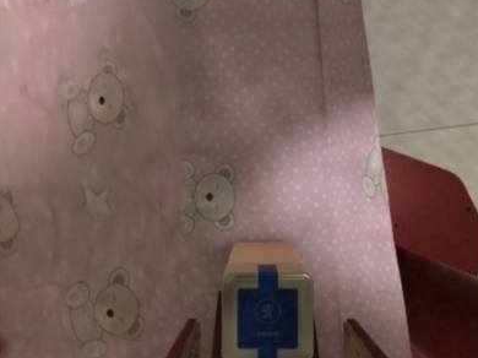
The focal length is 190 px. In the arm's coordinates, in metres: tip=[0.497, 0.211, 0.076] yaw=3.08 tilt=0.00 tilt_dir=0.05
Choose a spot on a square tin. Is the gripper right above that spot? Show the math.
Square tin: at (239, 250)
Spot straight below the gripper: (269, 324)
Gap right in the image ≈ -0.017 m
Gap up in the image ≈ 0.027 m
Image right, in the arm's axes = (cos(yaw), sin(yaw)) = (cos(3.08), sin(3.08)) = (-0.998, 0.062)
Image up, in the arm's axes = (-sin(yaw), cos(yaw)) = (-0.062, -0.998)
Move = gap right · image right + gap up · image up = -0.017 · (-0.998, 0.062) + 0.027 · (-0.062, -0.998) = (0.015, -0.028) m
New position = tip + move = (0.497, 0.211) + (0.015, -0.028) = (0.512, 0.183) m
Distance to move = √(0.015² + (-0.028)²) = 0.032 m
Lined up (within 0.02 m)? 0.032 ≥ 0.02, so no
